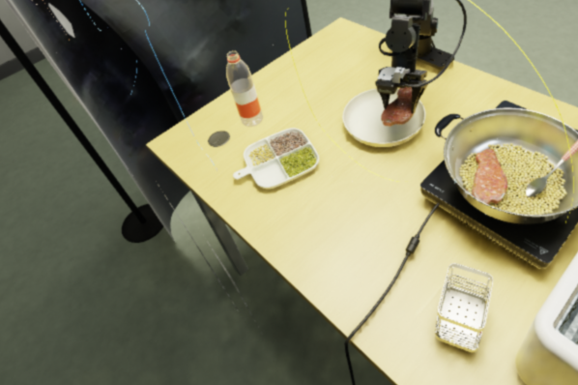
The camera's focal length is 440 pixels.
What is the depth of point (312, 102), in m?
1.240
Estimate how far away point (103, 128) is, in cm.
147.7
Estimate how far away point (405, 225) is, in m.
0.913
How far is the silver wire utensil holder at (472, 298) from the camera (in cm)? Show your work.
Actual span ≈ 13.3 cm
Edge pixels: (453, 346), (473, 269)
Span in pixels = √((473 - 453)² + (346 - 269)²) = 80 px
Depth = focal length × actual span / span in pixels = 440 × 13.3 / 80 = 73.2 cm
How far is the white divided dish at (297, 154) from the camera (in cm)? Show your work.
Actual span ≈ 20.6 cm
Edge pixels: (235, 178), (311, 144)
Span in pixels = √((311 - 235)² + (178 - 144)²) = 83 px
Depth = focal length × actual span / span in pixels = 440 × 20.6 / 83 = 109.2 cm
